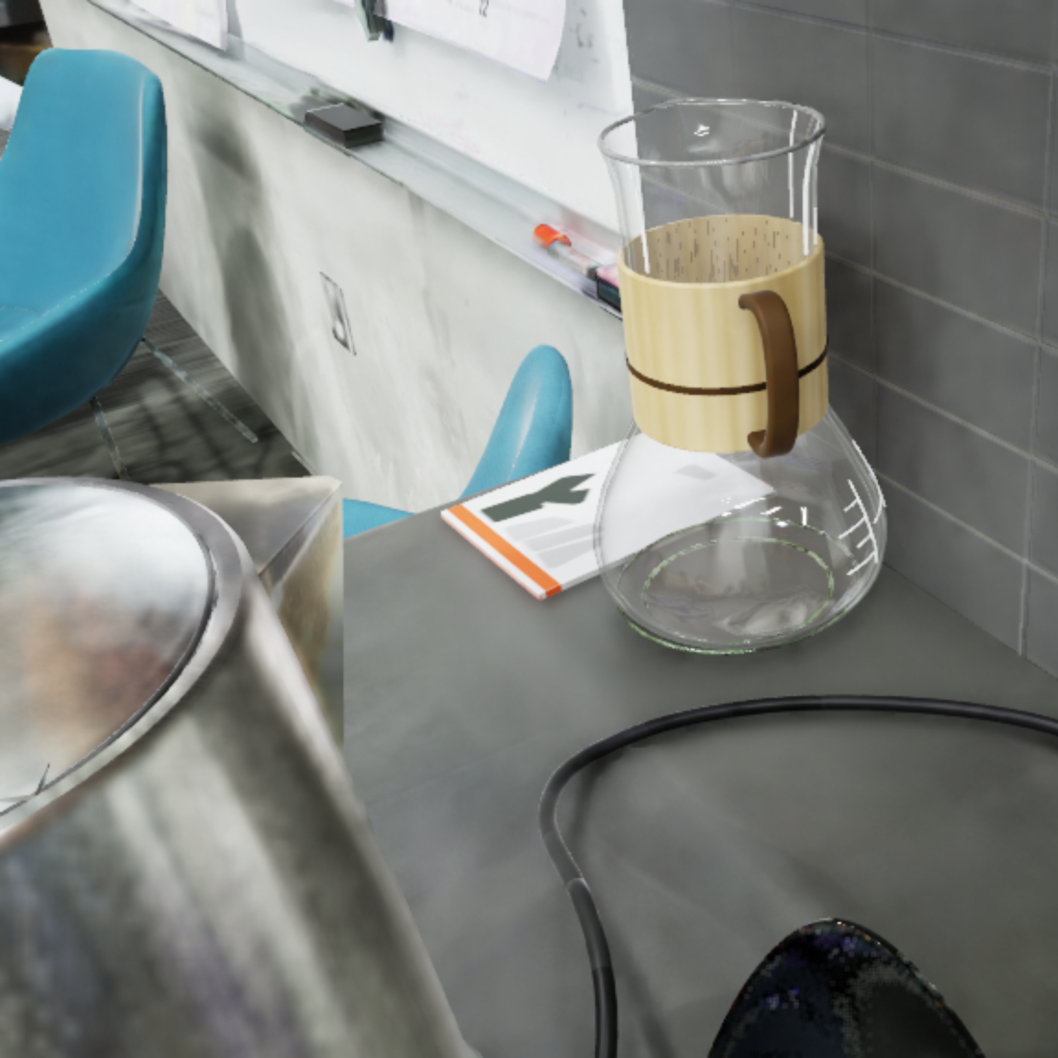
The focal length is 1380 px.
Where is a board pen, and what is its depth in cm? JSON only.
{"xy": [561, 247], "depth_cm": 113.6}
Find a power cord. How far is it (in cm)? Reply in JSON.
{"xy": [592, 930], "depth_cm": 40.6}
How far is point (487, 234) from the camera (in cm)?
121.3
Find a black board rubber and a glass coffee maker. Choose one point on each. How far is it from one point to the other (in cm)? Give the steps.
Black board rubber: at (351, 127), depth ~ 149.2 cm
Glass coffee maker: at (739, 349), depth ~ 53.1 cm
Gap across the image ~ 52.6 cm
Depth gap = 149.2 - 53.1 = 96.1 cm
Distance = sqrt(gap across the image**2 + depth gap**2) = sqrt(52.6**2 + 96.1**2) = 109.6 cm
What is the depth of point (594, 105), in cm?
108.7
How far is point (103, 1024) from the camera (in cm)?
19.5
